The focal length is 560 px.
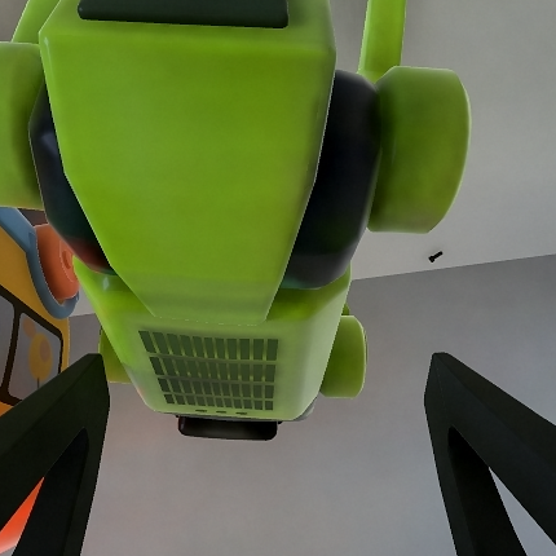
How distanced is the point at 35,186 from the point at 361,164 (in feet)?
0.14

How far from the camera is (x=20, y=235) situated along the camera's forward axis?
0.16 metres

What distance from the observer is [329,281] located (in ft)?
0.26

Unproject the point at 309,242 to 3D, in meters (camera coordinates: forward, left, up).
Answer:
(0.068, -0.004, 0.004)

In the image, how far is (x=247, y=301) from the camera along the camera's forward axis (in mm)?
72

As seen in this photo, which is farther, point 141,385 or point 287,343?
point 141,385

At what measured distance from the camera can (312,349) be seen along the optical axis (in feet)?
0.31

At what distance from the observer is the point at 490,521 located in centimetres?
9.9

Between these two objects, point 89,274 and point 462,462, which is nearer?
point 89,274

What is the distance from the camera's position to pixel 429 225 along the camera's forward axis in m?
0.07

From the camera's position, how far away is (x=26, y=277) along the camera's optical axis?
161 millimetres

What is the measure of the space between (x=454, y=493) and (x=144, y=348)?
0.06m

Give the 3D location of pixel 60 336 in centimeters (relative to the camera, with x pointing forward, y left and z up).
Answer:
(17.7, 6.9, -1.9)

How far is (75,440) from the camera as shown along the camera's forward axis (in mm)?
104

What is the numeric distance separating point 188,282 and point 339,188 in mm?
21

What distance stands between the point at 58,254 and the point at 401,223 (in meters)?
0.13

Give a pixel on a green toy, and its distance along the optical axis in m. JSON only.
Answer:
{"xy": [190, 242], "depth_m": 0.061}

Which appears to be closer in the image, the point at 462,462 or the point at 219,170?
the point at 219,170
